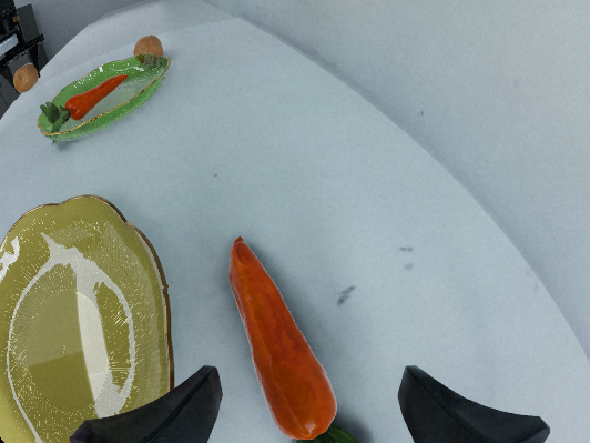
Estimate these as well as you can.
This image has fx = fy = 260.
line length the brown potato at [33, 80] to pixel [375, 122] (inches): 26.7
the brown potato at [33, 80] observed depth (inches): 11.9
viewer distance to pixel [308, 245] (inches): 8.1
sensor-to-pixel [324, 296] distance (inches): 7.2
